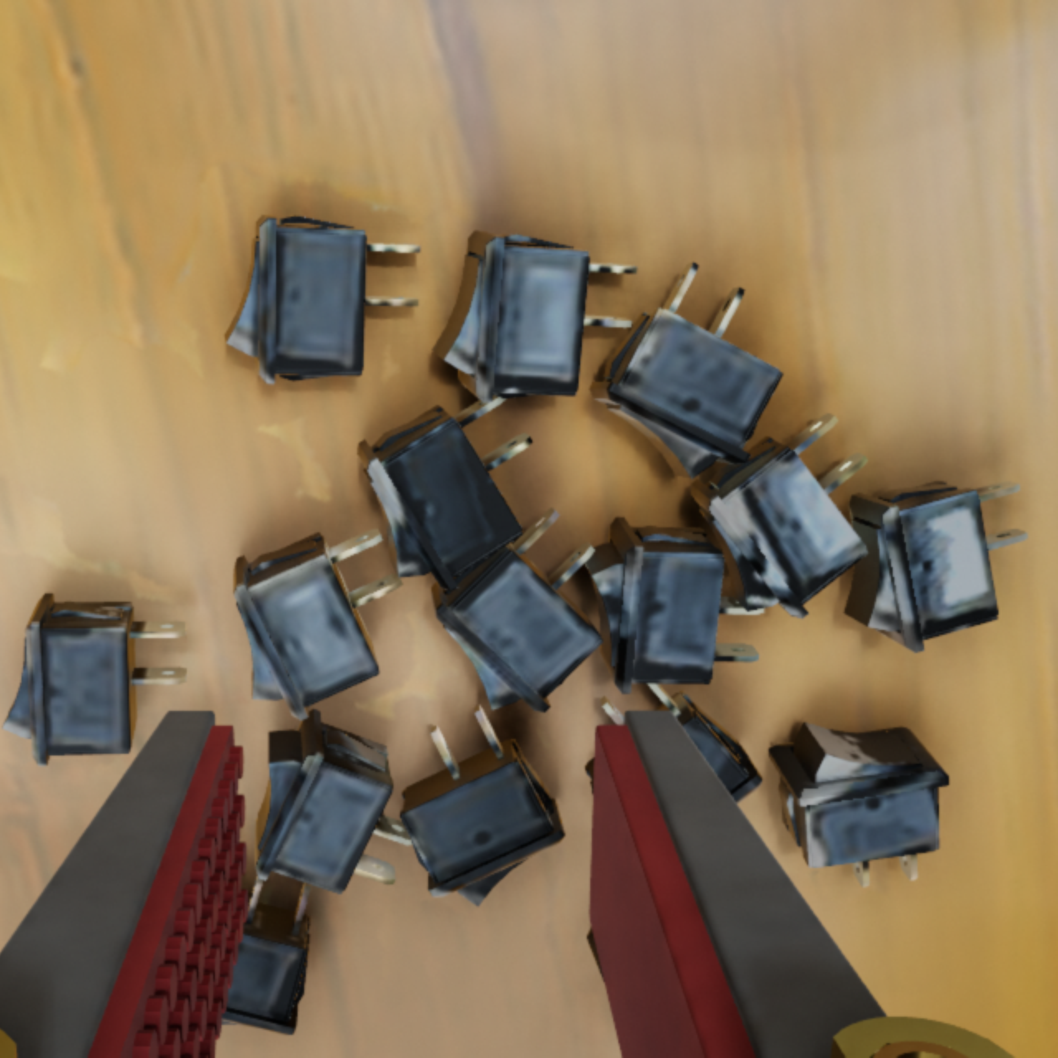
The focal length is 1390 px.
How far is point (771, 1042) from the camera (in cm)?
8.4
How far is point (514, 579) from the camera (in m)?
0.19
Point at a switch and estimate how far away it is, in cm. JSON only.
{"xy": [708, 382], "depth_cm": 17.9}
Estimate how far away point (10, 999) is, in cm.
8.8
